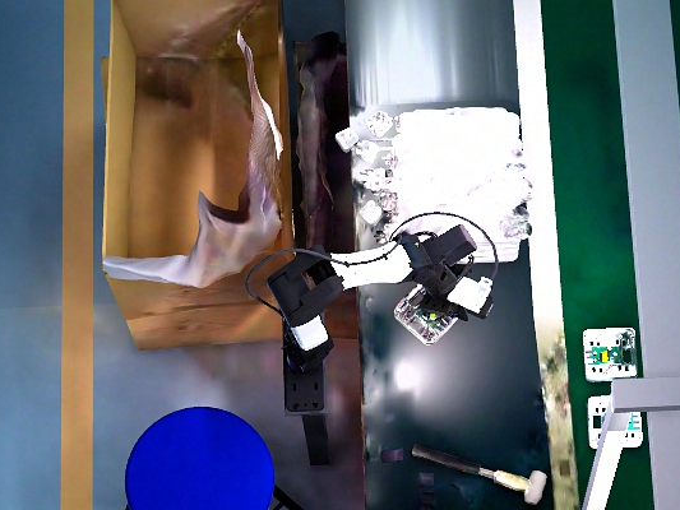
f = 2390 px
### From the camera, how far is the hammer at pixel (519, 482) in meters?
4.40 meters.

### From the camera, how far is the white housing at pixel (614, 357) in meters?
4.49 meters.

### Calculate the distance from the spot at pixel (568, 97) to the spot at pixel (522, 45). Use meters.
0.14 meters.

### I want to know how far the spot at pixel (568, 97) is from the camera. Use meters.
4.69 meters.

### Depth estimate for the spot at pixel (650, 476), please. Use meters.
4.43 meters.

### From where this photo was taken, how far away is the spot at pixel (160, 497) in meters?
4.73 meters.

